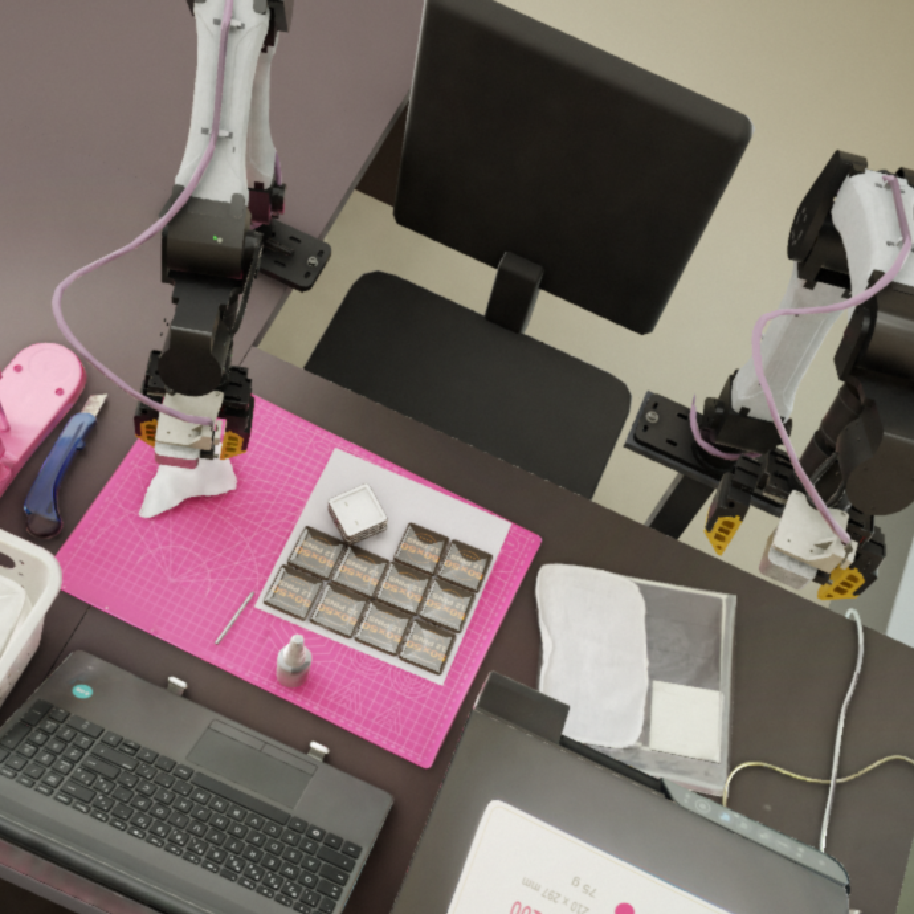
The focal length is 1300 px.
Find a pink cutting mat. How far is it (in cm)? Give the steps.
Position in the image: (130, 564)
Endpoints: (114, 471), (486, 654)
Apparent size = √((486 - 114)² + (654 - 471)²) = 415 px
True size ≈ 45.2 cm
Depth = focal length × true size / apparent size = 1300 × 45.2 / 415 = 141.6 cm
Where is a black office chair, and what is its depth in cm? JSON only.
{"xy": [640, 182], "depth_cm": 159.6}
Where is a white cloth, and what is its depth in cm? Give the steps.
Position in the image: (591, 664)
Endpoints: (589, 568), (594, 745)
Apparent size = √((594 - 589)² + (745 - 568)²) = 177 px
True size ≈ 20.3 cm
Depth = focal length × true size / apparent size = 1300 × 20.3 / 177 = 149.1 cm
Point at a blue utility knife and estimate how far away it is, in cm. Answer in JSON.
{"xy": [54, 466], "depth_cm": 139.5}
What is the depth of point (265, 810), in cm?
124.3
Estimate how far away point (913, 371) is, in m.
1.01
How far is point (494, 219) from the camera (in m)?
1.76
